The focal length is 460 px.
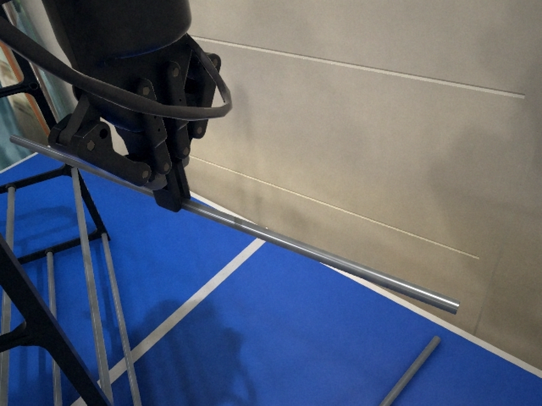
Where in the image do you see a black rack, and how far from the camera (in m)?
(11,278), 0.254 m

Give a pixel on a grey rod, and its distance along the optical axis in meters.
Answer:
[426,353], 0.547 meters

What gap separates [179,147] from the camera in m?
0.309

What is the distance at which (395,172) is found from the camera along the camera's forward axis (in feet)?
2.271

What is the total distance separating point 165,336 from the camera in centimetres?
60.8

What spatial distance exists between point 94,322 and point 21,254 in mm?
398

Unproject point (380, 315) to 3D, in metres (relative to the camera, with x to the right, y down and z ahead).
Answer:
(0.144, 0.147, 0.603)

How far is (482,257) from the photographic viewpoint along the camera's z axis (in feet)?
2.264

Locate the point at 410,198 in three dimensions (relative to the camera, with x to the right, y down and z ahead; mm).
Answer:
(213, -7, 704)

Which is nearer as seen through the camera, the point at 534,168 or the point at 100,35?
the point at 100,35

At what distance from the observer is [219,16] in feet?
2.336

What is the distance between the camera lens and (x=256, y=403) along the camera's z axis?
0.528 meters

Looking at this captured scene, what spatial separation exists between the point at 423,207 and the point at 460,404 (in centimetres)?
29.0

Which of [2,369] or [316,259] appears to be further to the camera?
[2,369]

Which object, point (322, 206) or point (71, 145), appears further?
point (322, 206)

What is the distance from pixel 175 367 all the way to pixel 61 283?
25.2 centimetres

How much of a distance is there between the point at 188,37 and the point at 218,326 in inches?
16.58

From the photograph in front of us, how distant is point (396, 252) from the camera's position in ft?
2.596

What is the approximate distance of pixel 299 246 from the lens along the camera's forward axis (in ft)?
0.956
